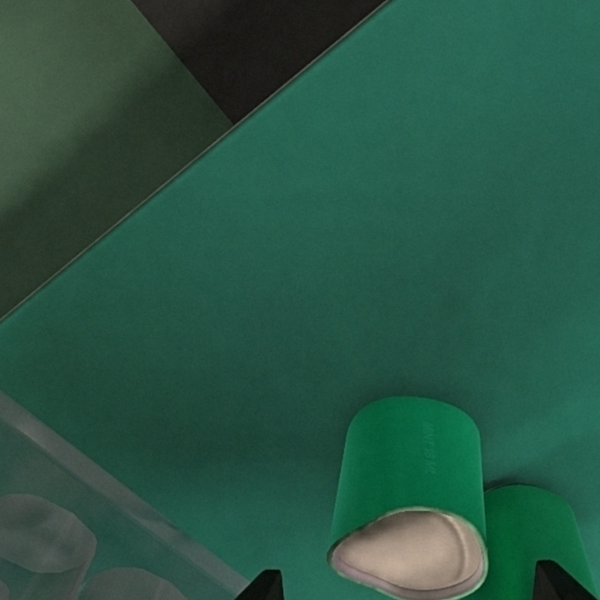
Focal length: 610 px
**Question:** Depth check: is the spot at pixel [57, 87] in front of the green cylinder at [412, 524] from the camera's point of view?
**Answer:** no

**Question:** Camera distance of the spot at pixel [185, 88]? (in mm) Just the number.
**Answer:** 864

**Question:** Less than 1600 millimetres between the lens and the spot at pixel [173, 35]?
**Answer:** yes

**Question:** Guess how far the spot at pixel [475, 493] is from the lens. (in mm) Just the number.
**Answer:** 110

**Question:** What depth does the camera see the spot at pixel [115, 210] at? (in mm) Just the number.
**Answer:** 970

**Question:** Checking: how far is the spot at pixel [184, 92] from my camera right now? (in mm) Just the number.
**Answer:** 867

